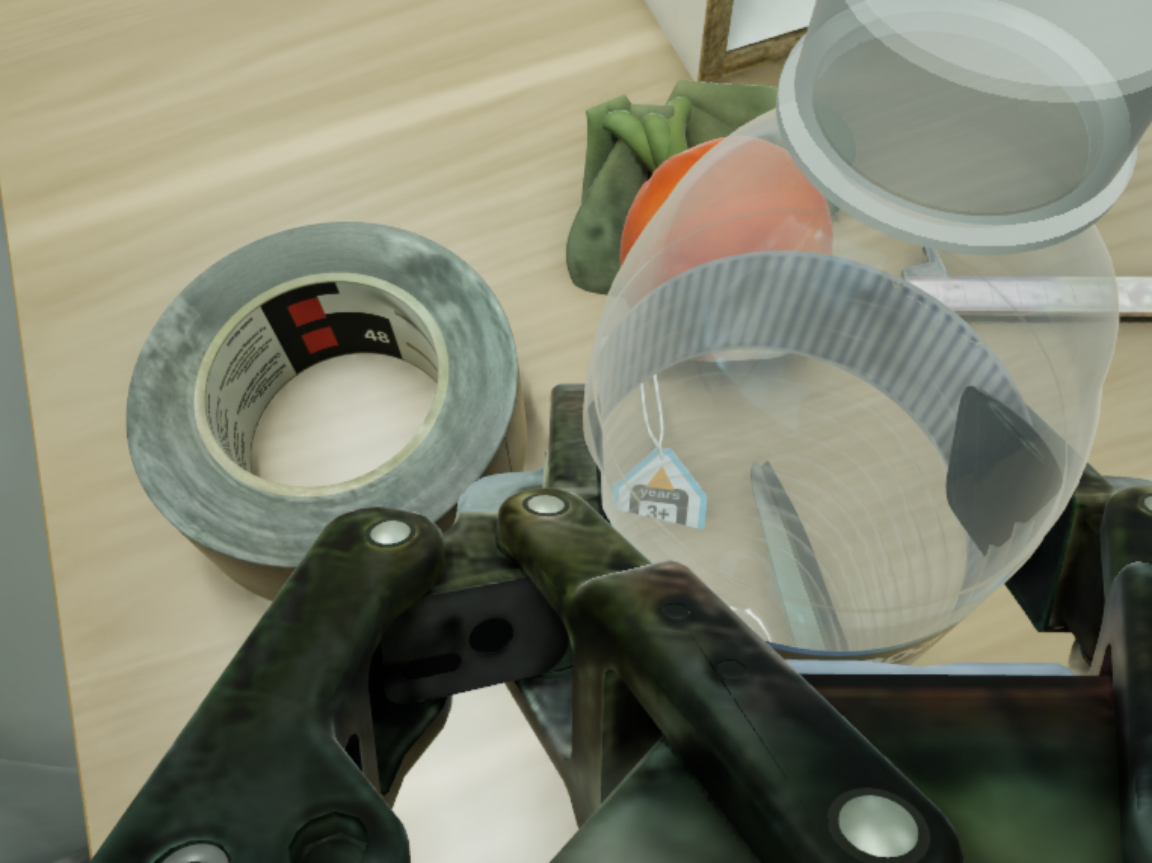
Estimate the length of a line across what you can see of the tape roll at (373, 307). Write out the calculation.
Real size ~ 12.7 cm
Edge pixels: (136, 472), (508, 322)
Size in pixels = sqrt((508 - 136)**2 + (472 - 322)**2) = 401 px
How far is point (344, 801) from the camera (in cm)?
7.8
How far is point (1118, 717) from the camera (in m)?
0.087
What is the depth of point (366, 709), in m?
0.100
